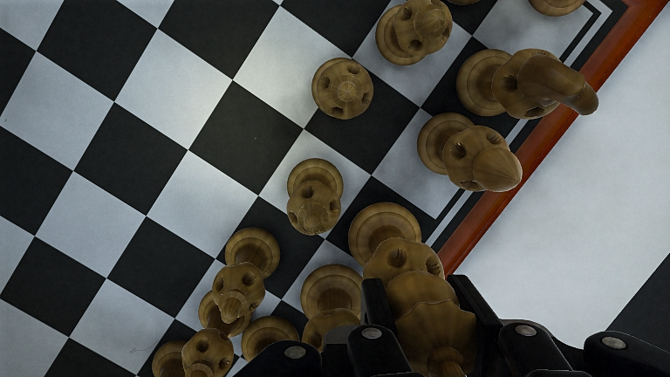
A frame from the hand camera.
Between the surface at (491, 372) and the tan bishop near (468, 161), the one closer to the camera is the surface at (491, 372).
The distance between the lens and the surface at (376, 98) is 22.7 centimetres.
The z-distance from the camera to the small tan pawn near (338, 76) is 17.4 centimetres.
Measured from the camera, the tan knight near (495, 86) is 18.0 centimetres away.
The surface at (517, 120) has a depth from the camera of 23.1 centimetres.
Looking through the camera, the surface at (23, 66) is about 21.9 centimetres away.
